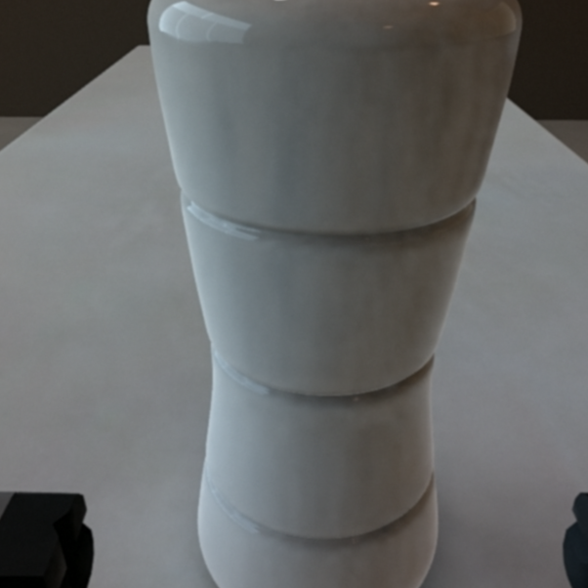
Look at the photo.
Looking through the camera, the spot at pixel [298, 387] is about 13.1 centimetres away.
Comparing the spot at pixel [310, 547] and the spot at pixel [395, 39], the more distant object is the spot at pixel [310, 547].
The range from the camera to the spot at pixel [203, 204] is 11.9 centimetres.
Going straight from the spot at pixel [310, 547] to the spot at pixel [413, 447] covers 3.2 centimetres.
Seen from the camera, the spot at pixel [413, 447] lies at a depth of 14.9 centimetres.
